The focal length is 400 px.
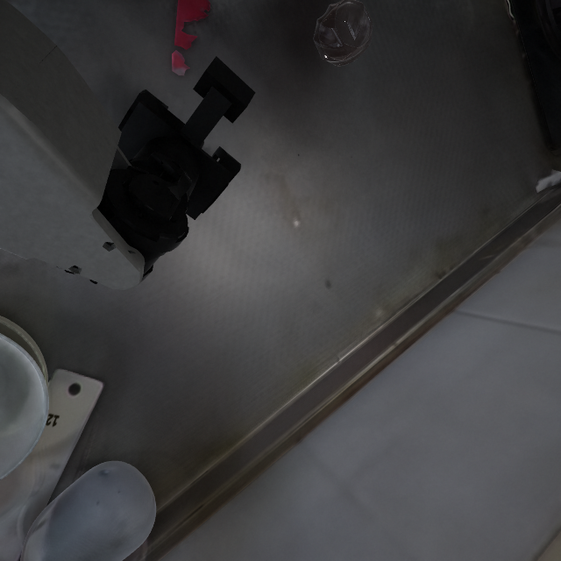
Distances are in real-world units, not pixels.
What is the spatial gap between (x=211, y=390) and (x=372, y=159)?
399 millimetres

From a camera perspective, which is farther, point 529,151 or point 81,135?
point 529,151

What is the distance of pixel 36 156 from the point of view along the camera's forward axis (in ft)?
0.633

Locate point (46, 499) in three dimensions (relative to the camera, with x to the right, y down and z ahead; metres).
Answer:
(-0.266, 0.249, 0.453)

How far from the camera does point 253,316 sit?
1.761ft

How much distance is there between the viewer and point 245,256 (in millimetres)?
523

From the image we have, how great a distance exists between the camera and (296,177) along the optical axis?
0.540 metres

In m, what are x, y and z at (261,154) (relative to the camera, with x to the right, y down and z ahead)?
(-0.024, -0.163, 0.516)

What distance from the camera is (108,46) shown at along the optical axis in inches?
17.01

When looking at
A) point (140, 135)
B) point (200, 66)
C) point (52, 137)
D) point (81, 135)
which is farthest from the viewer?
point (200, 66)

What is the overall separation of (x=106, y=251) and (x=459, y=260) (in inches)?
23.71

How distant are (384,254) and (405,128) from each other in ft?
0.634

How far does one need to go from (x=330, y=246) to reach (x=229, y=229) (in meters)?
0.153

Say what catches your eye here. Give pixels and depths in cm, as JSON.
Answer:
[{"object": "translucent whitish rounded container", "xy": [102, 508], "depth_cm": 39.8}, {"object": "clear pinkish faceted glass", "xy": [338, 45], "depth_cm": 49.7}, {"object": "small white scrap", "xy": [554, 175], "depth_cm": 74.0}]

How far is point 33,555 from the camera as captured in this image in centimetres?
38.9

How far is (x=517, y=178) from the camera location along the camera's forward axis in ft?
2.347

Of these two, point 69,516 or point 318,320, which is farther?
point 318,320

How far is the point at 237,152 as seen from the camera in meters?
0.503
